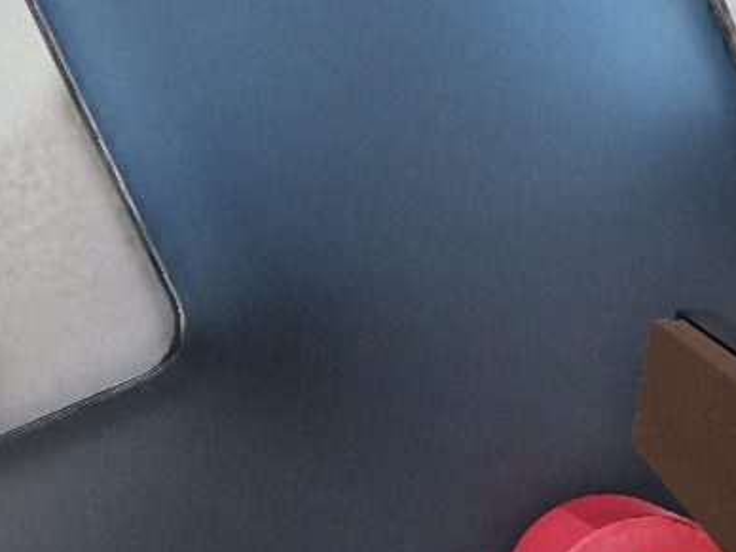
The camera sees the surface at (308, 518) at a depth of 10.9 centimetres.
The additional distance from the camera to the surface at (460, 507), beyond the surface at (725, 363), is 4.0 centimetres.
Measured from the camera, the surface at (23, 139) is 10.6 centimetres away.
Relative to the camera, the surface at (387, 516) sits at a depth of 11.0 centimetres.
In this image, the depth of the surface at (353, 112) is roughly 11.5 centimetres.
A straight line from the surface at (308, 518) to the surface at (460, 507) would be 2.2 centimetres long.
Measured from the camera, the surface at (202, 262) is 11.1 centimetres away.
